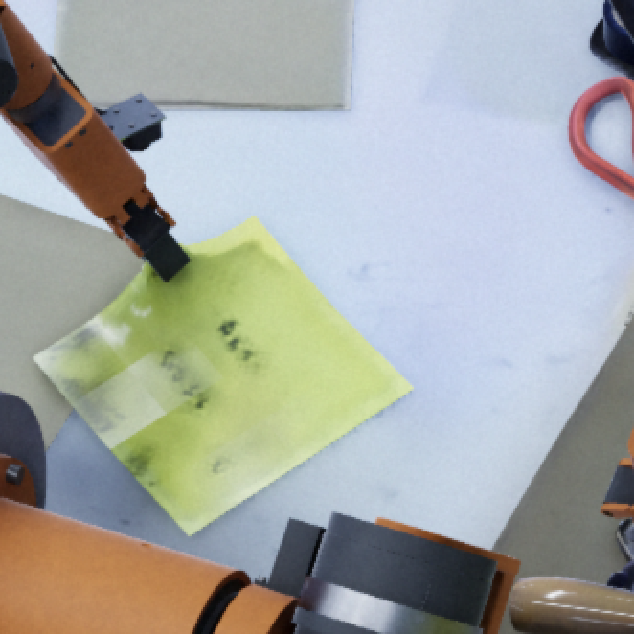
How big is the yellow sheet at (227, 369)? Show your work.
Real size ~ 17.4 cm
Edges: (119, 461), (320, 291)
Size in the image = sqrt((320 - 119)**2 + (461 - 291)**2) = 263 px
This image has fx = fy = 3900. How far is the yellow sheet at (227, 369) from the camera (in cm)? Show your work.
Distance from the camera = focal length * real size / size in the image = 3900 * 17.4 / 263 = 258.0 cm
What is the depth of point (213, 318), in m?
2.469
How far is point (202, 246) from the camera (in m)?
2.485
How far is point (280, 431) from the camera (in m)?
2.423
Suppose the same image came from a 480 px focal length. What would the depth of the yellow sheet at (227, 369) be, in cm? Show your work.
Distance from the camera = focal length * real size / size in the image = 480 * 17.4 / 263 = 31.8 cm
